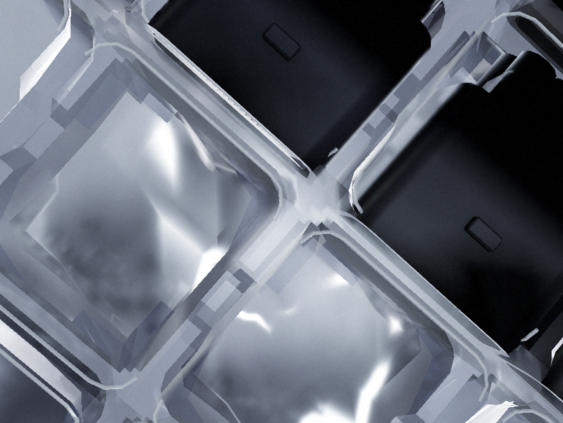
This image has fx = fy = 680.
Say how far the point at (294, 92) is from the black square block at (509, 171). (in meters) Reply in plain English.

distance from the point at (294, 92) to the black square block at (509, 171) is roughly 0.049 m

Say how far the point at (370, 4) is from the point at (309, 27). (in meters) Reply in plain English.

distance from the point at (370, 4) to the point at (309, 27) is roughly 0.014 m

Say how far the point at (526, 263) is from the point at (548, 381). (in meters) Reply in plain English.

distance from the point at (526, 263) to the point at (548, 381) is roughly 0.027 m

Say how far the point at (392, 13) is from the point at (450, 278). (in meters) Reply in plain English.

distance from the point at (392, 13) to the point at (450, 278) is roughly 0.058 m

